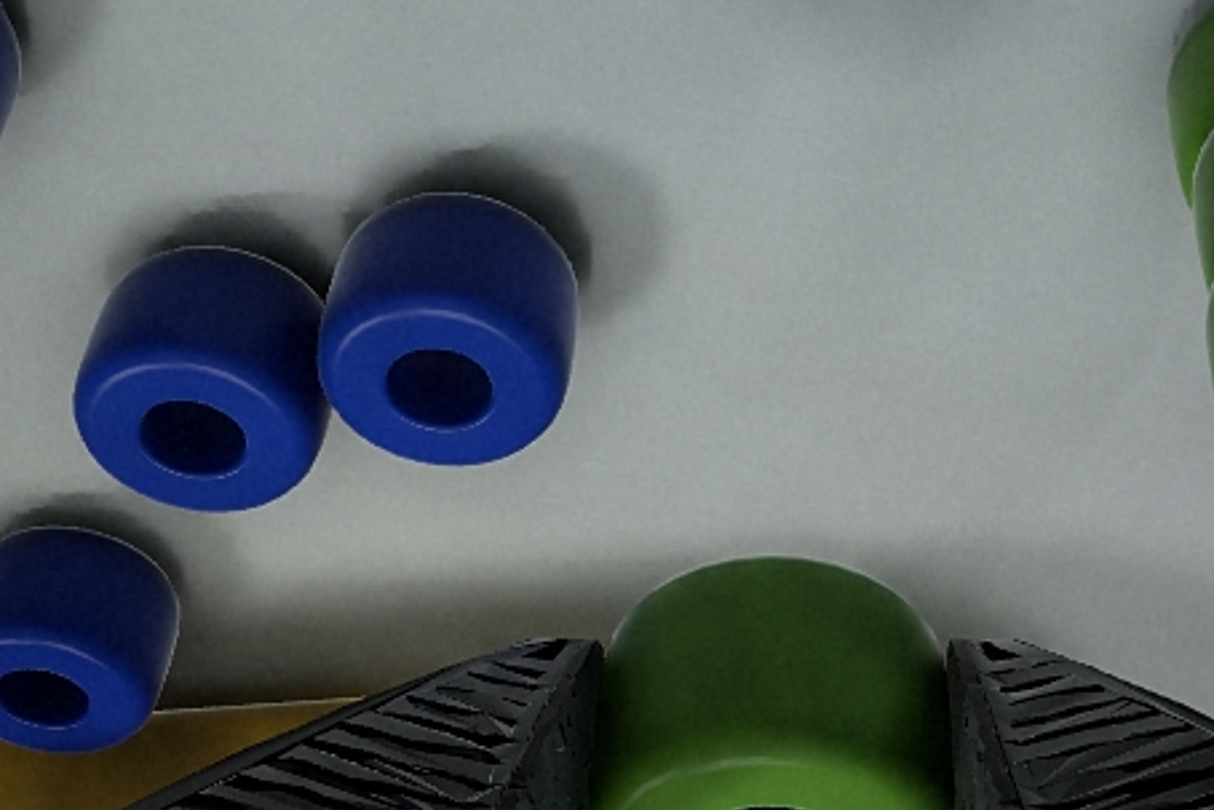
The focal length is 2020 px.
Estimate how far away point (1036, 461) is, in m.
0.258
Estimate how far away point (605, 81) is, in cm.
21.7
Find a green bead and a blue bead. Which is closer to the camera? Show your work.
Green bead: pixel (771, 760), depth ~ 14.3 cm
Blue bead: pixel (447, 284), depth ~ 21.4 cm
Compare the depths: 14.3 < 21.4
Closer to the camera: green bead
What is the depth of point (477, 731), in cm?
13.5
